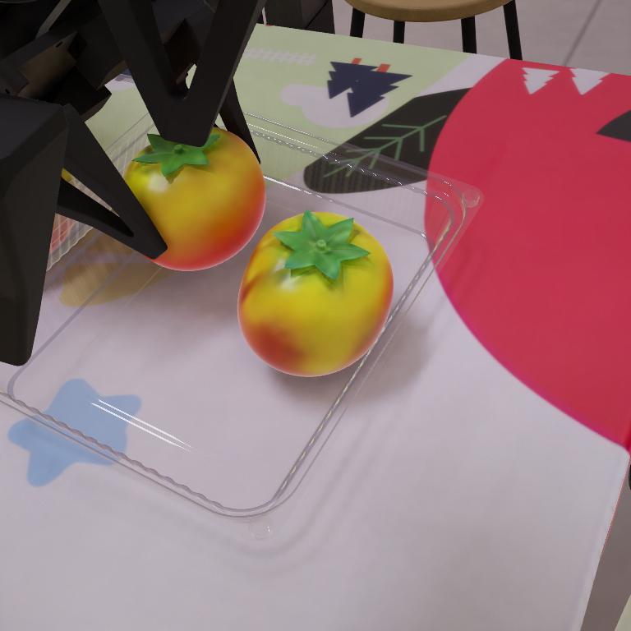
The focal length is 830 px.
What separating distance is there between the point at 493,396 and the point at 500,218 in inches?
4.89

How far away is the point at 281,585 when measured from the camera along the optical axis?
12.50 inches

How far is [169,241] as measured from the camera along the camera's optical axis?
0.385 m

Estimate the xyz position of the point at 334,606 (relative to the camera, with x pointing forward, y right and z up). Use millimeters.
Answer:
(309, 7, -108)

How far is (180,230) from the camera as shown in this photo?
1.251ft

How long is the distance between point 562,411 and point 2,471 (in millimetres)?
247

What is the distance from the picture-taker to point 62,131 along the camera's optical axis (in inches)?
5.24

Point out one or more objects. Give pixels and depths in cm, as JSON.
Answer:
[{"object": "red yellow tomato", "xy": [323, 317], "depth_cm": 34.4}]

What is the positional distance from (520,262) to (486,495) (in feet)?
0.461

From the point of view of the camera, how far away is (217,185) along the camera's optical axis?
38.3 cm

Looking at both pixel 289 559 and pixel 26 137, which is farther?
pixel 289 559

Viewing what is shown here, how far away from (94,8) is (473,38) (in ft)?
3.435

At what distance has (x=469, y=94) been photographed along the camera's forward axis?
542 millimetres

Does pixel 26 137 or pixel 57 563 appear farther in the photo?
pixel 57 563

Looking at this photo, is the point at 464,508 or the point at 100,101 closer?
the point at 464,508

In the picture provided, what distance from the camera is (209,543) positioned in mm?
333

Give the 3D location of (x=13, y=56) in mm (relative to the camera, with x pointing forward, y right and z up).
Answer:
(342, -124, 106)

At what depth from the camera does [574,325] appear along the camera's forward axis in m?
0.394
